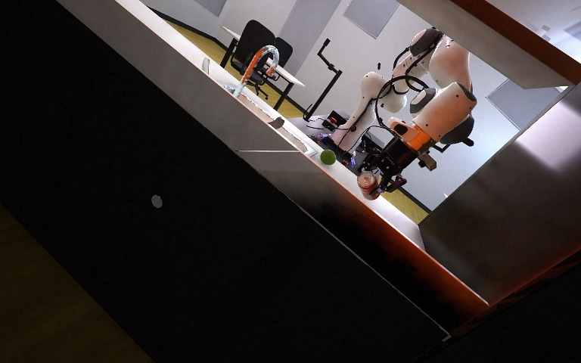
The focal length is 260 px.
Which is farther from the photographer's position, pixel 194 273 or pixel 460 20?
pixel 194 273

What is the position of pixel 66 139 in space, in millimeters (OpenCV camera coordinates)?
(-721, -135, 835)

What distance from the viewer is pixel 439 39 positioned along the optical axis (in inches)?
35.38

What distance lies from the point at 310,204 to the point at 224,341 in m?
0.547

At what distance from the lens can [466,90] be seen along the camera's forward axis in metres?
0.608

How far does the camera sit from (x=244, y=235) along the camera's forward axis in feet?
2.252

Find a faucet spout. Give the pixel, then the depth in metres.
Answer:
(253, 66), 0.672 metres

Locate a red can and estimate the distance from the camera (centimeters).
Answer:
(364, 178), 75.9 centimeters

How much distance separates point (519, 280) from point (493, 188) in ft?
1.348

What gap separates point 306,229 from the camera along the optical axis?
2.038 feet

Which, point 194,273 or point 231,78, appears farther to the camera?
point 231,78

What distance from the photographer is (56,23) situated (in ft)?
2.410

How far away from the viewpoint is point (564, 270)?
1.540ft

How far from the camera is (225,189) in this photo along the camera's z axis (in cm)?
67.3

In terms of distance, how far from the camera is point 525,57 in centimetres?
44.2

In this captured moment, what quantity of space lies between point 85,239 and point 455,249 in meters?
1.226

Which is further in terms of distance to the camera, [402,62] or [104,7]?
[402,62]

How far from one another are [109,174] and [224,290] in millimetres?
503

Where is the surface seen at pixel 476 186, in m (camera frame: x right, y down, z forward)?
(0.671, 0.018, 0.935)
